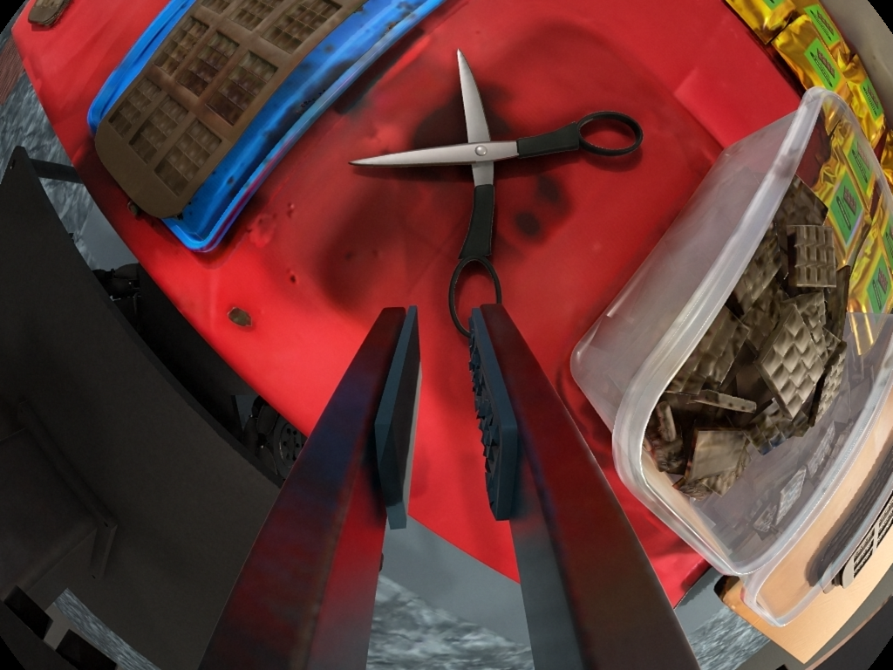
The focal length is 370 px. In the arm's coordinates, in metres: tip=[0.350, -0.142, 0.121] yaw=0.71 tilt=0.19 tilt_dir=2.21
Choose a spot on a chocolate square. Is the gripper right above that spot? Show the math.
Chocolate square: at (722, 449)
Where the gripper would land: (442, 310)
Gap right in the image ≈ 0.126 m
Gap up in the image ≈ -0.061 m
Image right, in the arm's axes = (cos(yaw), sin(yaw)) = (cos(0.71), sin(0.71)) = (0.758, 0.652)
Image up, in the arm's axes = (-sin(yaw), cos(yaw)) = (-0.652, 0.758)
Move = gap right · image right + gap up · image up = 0.126 · (0.758, 0.652) + (-0.061) · (-0.652, 0.758) = (0.135, 0.036) m
Goal = tip + move = (0.350, -0.142) + (0.135, 0.036) = (0.485, -0.106) m
Distance to move = √(0.135² + 0.036²) = 0.140 m
Lined up (within 0.02 m)? 0.140 ≥ 0.02, so no
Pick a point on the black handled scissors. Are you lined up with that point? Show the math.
Black handled scissors: at (476, 246)
Where the gripper would land: (442, 310)
Gap right in the image ≈ 0.016 m
Gap up in the image ≈ 0.029 m
Image right, in the arm's axes = (cos(yaw), sin(yaw)) = (cos(0.71), sin(0.71)) = (0.758, 0.652)
Image up, in the arm's axes = (-sin(yaw), cos(yaw)) = (-0.652, 0.758)
Move = gap right · image right + gap up · image up = 0.016 · (0.758, 0.652) + 0.029 · (-0.652, 0.758) = (-0.007, 0.032) m
Goal = tip + move = (0.350, -0.142) + (-0.007, 0.032) = (0.343, -0.110) m
Distance to move = √((-0.007)² + 0.032²) = 0.033 m
Lined up (within 0.02 m)? 0.033 ≥ 0.02, so no
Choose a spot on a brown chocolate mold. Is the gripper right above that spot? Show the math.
Brown chocolate mold: at (207, 51)
Where the gripper would land: (442, 310)
Gap right in the image ≈ -0.126 m
Gap up in the image ≈ 0.157 m
Image right, in the arm's axes = (cos(yaw), sin(yaw)) = (cos(0.71), sin(0.71)) = (0.758, 0.652)
Image up, in the arm's axes = (-sin(yaw), cos(yaw)) = (-0.652, 0.758)
Move = gap right · image right + gap up · image up = -0.126 · (0.758, 0.652) + 0.157 · (-0.652, 0.758) = (-0.198, 0.037) m
Goal = tip + move = (0.350, -0.142) + (-0.198, 0.037) = (0.152, -0.105) m
Distance to move = √((-0.198)² + 0.037²) = 0.201 m
Lined up (within 0.02 m)? 0.201 ≥ 0.02, so no
